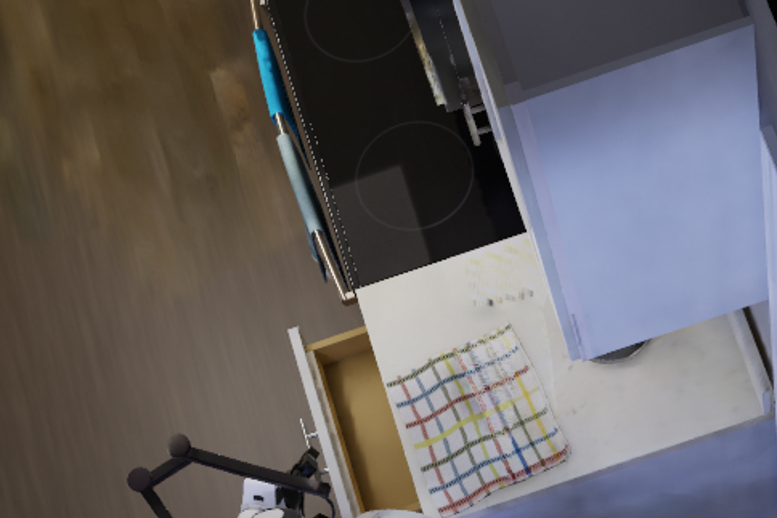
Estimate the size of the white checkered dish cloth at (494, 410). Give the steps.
Actual size: about 25.7 cm
Edges: (415, 449), (544, 387)
Size in the image = sqrt((544 - 415)^2 + (449 - 387)^2) = 143 px
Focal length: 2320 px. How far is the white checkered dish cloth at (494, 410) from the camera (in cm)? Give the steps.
Distance = focal length * actual size / size in the image = 2320 * 25.7 / 143 = 417.0 cm
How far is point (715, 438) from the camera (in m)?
4.238
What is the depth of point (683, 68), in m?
2.901
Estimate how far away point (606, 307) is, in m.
3.524
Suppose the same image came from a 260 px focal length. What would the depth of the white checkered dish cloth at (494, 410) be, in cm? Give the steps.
Distance = focal length * actual size / size in the image = 260 * 25.7 / 143 = 46.7 cm
